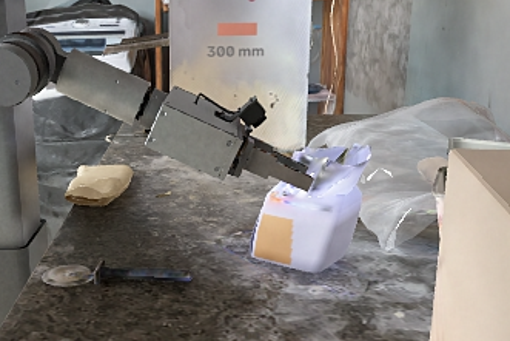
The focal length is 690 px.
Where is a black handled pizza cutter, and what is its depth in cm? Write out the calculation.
Pixel: (99, 273)
Opposite edges: (43, 275), (176, 268)
Size in pixels = √((176 − 43)² + (275 − 268)²) = 133 px
Real size ≈ 17.7 cm
Depth = focal length × real size ÷ size in pixels = 690 × 17.7 ÷ 133 = 91.8 cm
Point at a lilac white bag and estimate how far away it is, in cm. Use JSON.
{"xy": [332, 209], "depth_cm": 87.8}
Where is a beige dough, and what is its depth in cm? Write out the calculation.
Pixel: (90, 184)
Opposite edges: (69, 185), (127, 185)
Size in pixels = 127 − 69 = 58 px
Real size ≈ 10.7 cm
Depth = focal length × real size ÷ size in pixels = 690 × 10.7 ÷ 58 = 127.3 cm
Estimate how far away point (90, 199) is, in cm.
118.5
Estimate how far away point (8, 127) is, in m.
1.062
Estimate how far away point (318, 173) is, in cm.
87.4
